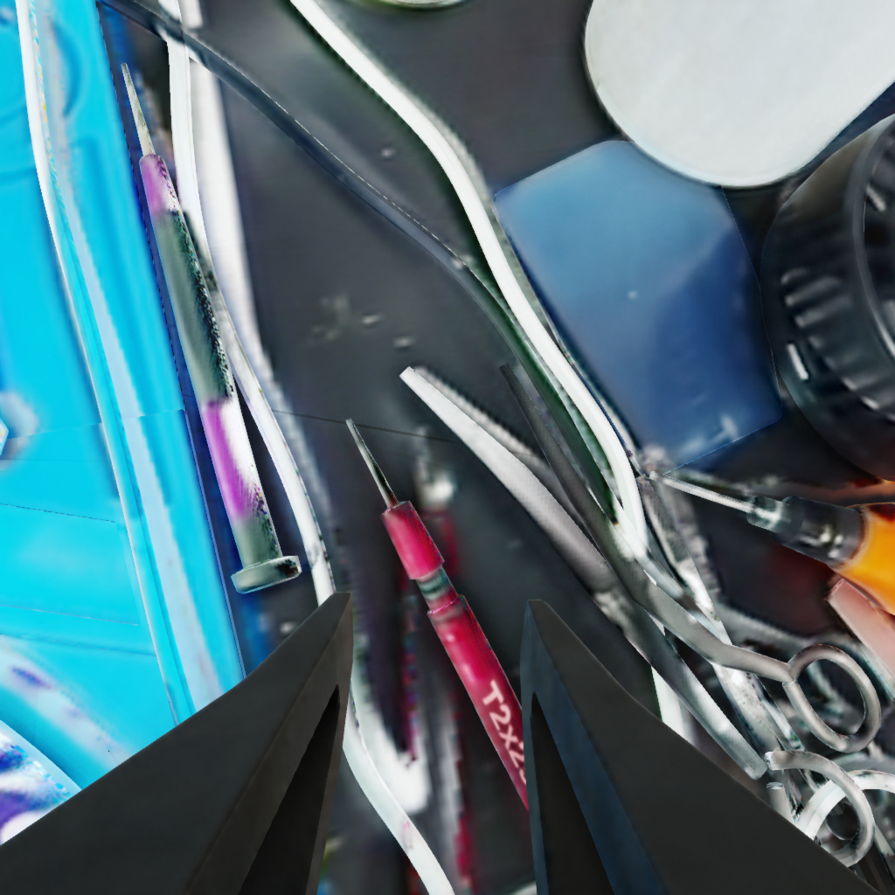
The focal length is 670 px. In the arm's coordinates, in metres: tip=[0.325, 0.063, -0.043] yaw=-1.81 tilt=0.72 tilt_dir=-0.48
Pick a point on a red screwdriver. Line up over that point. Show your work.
Red screwdriver: at (416, 544)
Going straight down, the gripper lands at: (409, 615)
Error right in the image ≈ -0.001 m
Error up in the image ≈ 0.014 m
Image right, in the arm's axes = (cos(yaw), sin(yaw)) = (cos(-1.81), sin(-1.81)) = (-0.237, -0.972)
Image up, in the arm's axes = (-sin(yaw), cos(yaw)) = (0.972, -0.237)
Move = error right × image right + error up × image up = -0.001 × (-0.237, -0.972) + 0.014 × (0.972, -0.237) = (0.014, -0.002) m
Target = tip + move = (0.325, 0.063) + (0.014, -0.002) = (0.339, 0.061) m
Length of the move = √(0.014² + (-0.002)²) = 0.014 m
Lined up already (within 0.02 m)? 0.014 < 0.02, so yes
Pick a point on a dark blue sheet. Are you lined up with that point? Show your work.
Dark blue sheet: at (631, 245)
Going straight down, the gripper lands at: (409, 615)
Error right in the image ≈ 0.052 m
Error up in the image ≈ 0.093 m
Image right, in the arm's axes = (cos(yaw), sin(yaw)) = (cos(-1.81), sin(-1.81)) = (-0.237, -0.972)
Image up, in the arm's axes = (-sin(yaw), cos(yaw)) = (0.972, -0.237)
Move = error right × image right + error up × image up = 0.052 × (-0.237, -0.972) + 0.093 × (0.972, -0.237) = (0.078, -0.073) m
Target = tip + move = (0.325, 0.063) + (0.078, -0.073) = (0.403, -0.010) m
Length of the move = √(0.078² + (-0.073)²) = 0.107 m
Lined up (within 0.02 m)? 0.107 ≥ 0.02, so no
